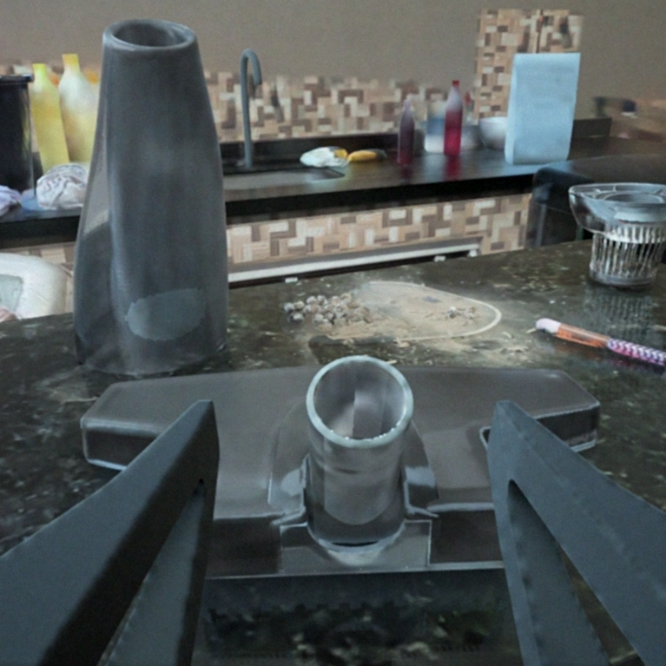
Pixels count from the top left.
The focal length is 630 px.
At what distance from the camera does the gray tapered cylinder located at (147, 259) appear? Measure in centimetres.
Roughly 34.0 cm.
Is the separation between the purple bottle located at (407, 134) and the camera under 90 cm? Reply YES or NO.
NO.
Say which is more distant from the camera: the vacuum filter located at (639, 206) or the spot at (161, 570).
The vacuum filter located at (639, 206).
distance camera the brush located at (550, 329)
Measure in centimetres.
Roughly 40.0 cm.
